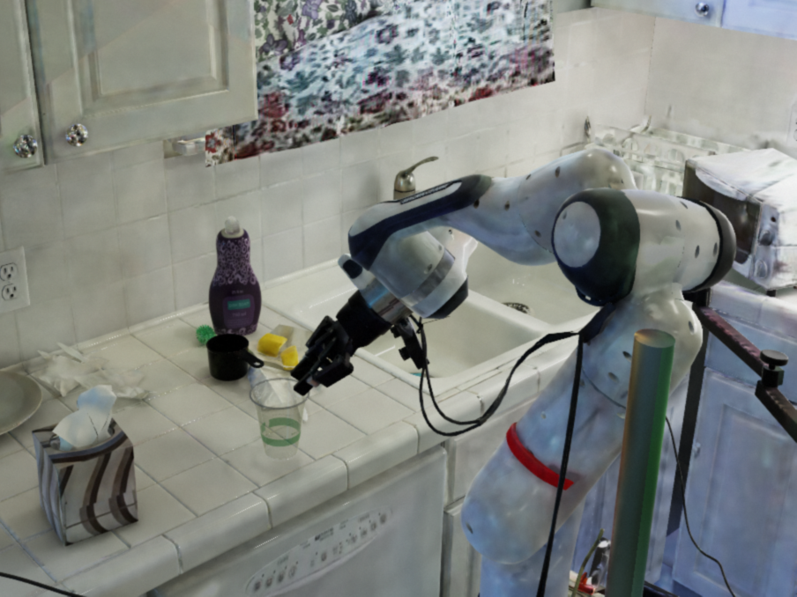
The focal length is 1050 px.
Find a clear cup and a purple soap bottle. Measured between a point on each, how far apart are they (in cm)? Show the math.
Clear cup: at (286, 432), depth ≈ 163.8 cm
Purple soap bottle: at (240, 279), depth ≈ 202.1 cm
Gap across the image ≈ 25.6 cm
Depth gap = 202.1 - 163.8 = 38.3 cm
Distance = √(gap across the image² + depth gap²) = √(25.6² + 38.3²) = 46.1 cm
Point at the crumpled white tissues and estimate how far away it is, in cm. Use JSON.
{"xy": [128, 384], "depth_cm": 188.6}
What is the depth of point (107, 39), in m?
1.52
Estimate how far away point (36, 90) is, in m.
1.48
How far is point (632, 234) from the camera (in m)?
1.06
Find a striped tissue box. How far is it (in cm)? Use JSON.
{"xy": [99, 489], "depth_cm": 146.6}
